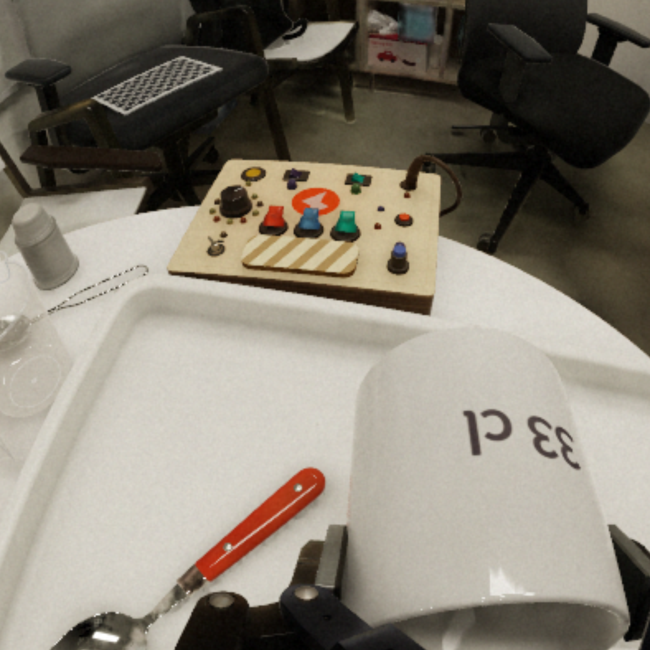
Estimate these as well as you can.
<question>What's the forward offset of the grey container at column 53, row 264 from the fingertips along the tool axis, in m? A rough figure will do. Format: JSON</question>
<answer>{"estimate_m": 0.21}</answer>
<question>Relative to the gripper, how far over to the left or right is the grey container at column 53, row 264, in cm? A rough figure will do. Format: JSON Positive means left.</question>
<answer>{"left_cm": 30}</answer>
